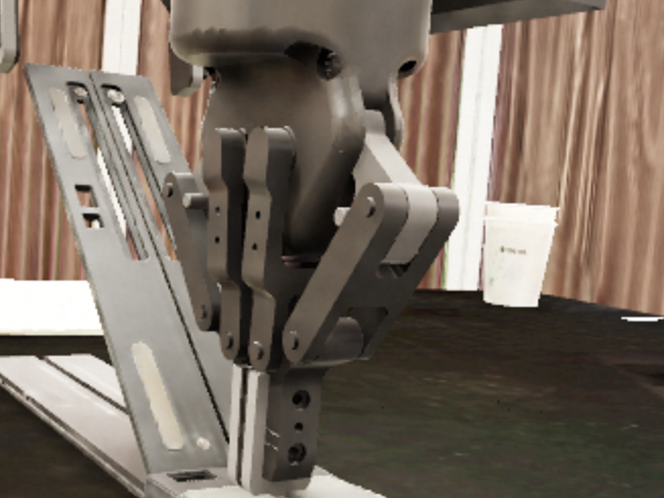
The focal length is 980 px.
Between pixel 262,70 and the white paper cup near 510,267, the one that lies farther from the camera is the white paper cup near 510,267.
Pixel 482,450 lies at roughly 41.4 cm from the camera.
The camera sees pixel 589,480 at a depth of 38.2 cm.
